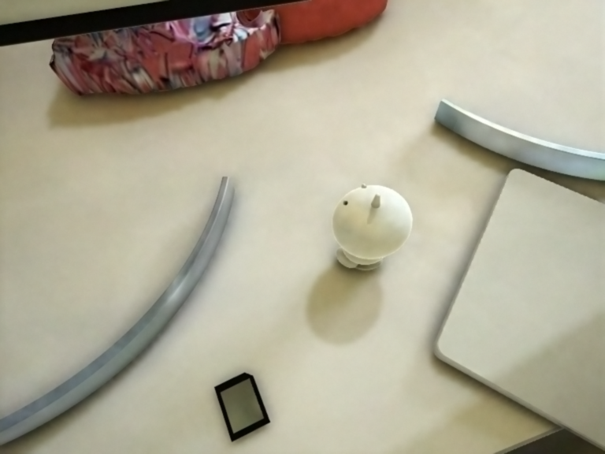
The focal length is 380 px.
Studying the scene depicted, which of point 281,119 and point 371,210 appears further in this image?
point 281,119

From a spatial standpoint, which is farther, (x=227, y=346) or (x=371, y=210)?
(x=227, y=346)

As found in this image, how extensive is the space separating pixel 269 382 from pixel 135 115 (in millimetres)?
264

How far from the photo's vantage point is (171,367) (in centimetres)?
24.0

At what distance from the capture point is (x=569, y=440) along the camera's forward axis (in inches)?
11.37

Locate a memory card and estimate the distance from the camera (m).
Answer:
[249,403], 0.225 m

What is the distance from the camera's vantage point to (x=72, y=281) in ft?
0.889

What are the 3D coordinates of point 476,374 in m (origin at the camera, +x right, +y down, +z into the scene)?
(0.102, 0.086, 0.221)

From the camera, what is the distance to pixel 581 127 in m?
0.313

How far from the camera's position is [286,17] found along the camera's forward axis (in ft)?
1.155

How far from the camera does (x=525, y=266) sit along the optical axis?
24.9 centimetres

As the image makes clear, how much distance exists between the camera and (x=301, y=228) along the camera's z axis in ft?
0.924

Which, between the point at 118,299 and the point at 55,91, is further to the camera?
the point at 55,91

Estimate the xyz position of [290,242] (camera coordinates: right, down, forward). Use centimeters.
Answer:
(-0.9, 1.1, 27.7)

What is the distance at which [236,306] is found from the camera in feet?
0.841

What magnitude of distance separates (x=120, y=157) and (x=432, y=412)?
304 millimetres

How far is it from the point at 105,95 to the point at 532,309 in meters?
0.397

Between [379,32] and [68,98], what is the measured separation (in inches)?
12.26
